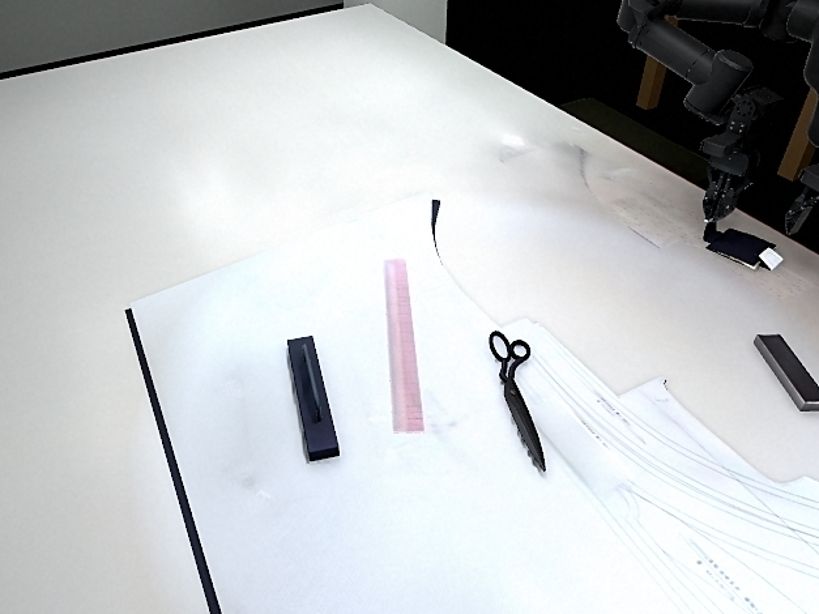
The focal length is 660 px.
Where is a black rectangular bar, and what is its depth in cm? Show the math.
Location: (789, 370)
Edge pixels: (761, 334), (818, 411)
Span in the image = √((818 - 761)² + (411 - 334)²) = 96 px
Physical span ≈ 15.7 cm
Distance = focal length × physical span / span in the image = 660 × 15.7 / 96 = 107.9 cm
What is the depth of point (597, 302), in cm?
131.7
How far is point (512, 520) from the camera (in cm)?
95.6
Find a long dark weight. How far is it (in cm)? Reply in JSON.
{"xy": [310, 393], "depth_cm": 113.6}
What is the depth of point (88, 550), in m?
0.965
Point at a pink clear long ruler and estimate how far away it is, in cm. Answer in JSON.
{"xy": [393, 290], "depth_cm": 137.4}
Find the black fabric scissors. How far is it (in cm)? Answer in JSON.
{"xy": [534, 446], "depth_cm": 103.4}
